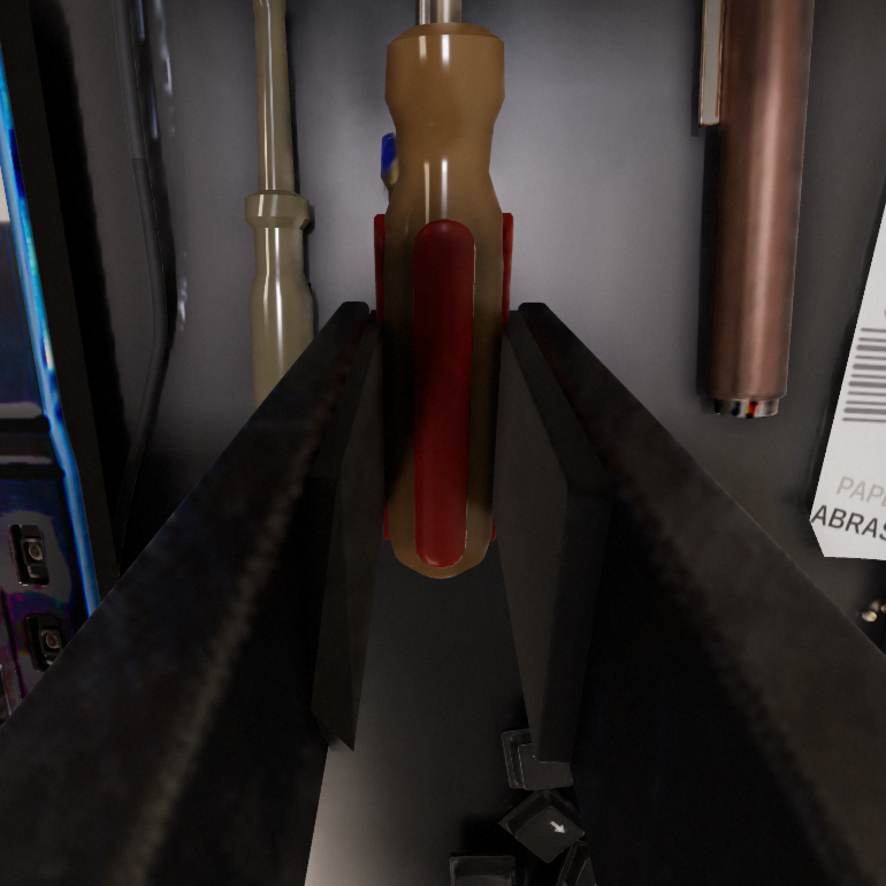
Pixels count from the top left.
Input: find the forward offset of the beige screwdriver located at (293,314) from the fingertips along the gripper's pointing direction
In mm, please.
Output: 40 millimeters.
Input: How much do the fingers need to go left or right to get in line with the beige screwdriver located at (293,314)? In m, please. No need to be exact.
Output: Left by 0.03 meters.
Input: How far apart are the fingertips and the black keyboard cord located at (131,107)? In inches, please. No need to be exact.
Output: 4 inches.
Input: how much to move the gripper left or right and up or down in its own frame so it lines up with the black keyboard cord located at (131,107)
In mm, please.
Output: Left by 62 millimeters, up by 43 millimeters.
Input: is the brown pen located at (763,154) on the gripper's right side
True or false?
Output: True.
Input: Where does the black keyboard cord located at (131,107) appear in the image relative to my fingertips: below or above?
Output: Above.
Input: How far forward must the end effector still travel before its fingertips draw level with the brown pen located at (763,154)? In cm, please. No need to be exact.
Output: 4 centimeters.
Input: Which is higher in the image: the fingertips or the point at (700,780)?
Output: The fingertips.
